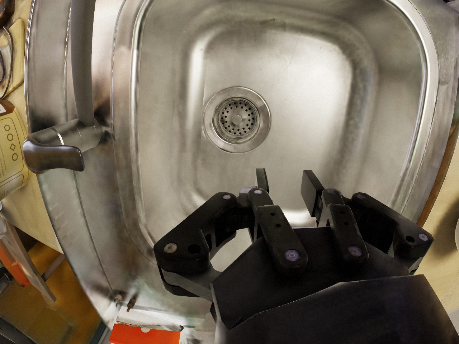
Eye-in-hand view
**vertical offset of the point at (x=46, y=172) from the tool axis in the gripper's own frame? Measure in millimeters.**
down 11

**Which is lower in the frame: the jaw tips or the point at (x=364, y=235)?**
the point at (x=364, y=235)

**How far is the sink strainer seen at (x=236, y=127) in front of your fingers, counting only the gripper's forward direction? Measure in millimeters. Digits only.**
240

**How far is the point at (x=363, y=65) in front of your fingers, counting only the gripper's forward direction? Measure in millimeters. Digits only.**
192

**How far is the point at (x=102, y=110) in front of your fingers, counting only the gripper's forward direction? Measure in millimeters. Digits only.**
69

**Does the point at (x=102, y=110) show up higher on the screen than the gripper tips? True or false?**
true

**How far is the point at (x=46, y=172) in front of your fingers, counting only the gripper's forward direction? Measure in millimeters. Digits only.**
20

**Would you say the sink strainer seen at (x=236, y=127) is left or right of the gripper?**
left

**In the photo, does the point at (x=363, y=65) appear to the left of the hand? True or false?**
false

